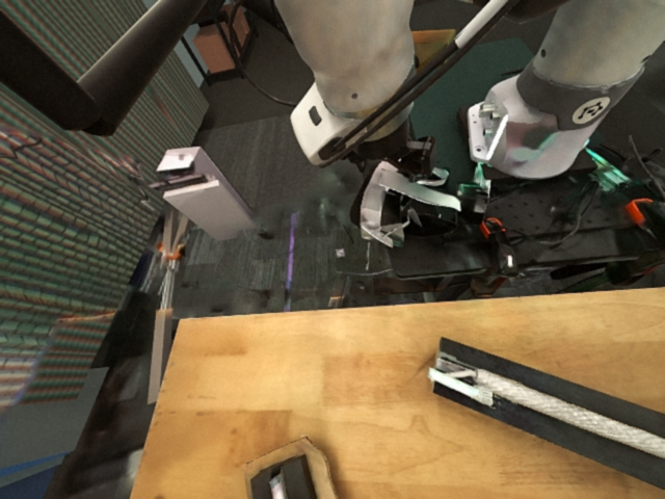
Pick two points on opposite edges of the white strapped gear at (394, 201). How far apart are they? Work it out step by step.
True size ≈ 20.2 cm
Opposite edges: (357, 226), (445, 169)
Apparent size = sqrt((445 - 357)^2 + (226 - 169)^2) = 105 px
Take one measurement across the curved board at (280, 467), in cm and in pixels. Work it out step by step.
True size ≈ 10.8 cm
Opposite edges: (243, 467), (329, 467)
Apparent size = 329 - 243 = 86 px
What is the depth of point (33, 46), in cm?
11.3
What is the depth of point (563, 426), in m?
0.243
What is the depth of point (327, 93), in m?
0.195
